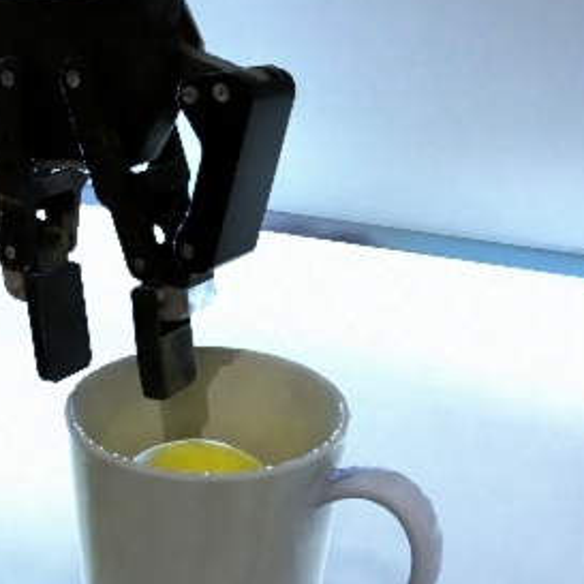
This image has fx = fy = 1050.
depth of pixel (270, 540)
(A) 5 in
(B) 12 in
(C) 8 in
(D) 3 in
=> (B) 12 in
Can you tell how far pixel (488, 148) is from the camera?
(A) 9 in
(B) 5 in
(C) 26 in
(D) 15 in
=> (C) 26 in
Which of pixel (202, 73) and pixel (559, 512) is at the greater distance from the camera?
(A) pixel (559, 512)
(B) pixel (202, 73)
=> (A) pixel (559, 512)
Which object lies further away from the lens, pixel (97, 383) or the mug @ (174, 557)?
(A) pixel (97, 383)
(B) the mug @ (174, 557)
=> (A) pixel (97, 383)
Let me know the depth of pixel (219, 383).
(A) 15 in
(B) 5 in
(C) 10 in
(D) 7 in
=> (A) 15 in
how far away is pixel (75, 578) from the camera in this shot
(A) 10 in
(B) 16 in
=> (B) 16 in
What is the Euclidean distance between the mug @ (174, 557) and pixel (219, 383)?
(A) 3 in
(B) 5 in
=> (A) 3 in
